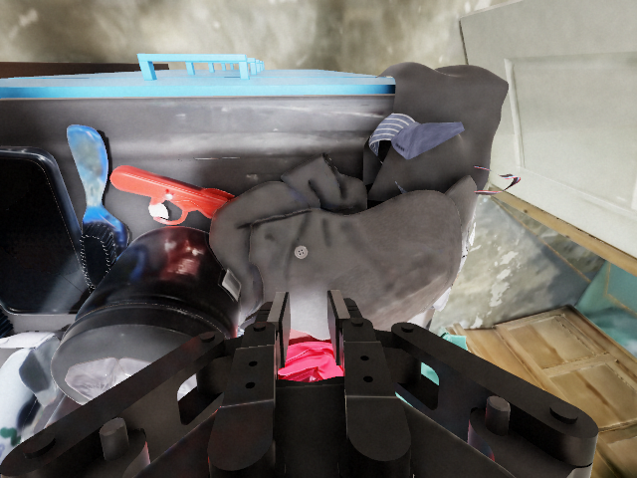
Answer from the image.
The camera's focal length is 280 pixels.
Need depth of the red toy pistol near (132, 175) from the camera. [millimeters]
230 millimeters

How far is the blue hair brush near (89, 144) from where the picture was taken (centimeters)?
21 centimeters

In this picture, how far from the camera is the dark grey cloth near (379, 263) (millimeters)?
245 millimeters

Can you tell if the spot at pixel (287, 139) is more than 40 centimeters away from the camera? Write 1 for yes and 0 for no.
0

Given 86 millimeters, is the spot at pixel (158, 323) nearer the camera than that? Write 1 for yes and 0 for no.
0

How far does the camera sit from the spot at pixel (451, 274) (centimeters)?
24 centimeters

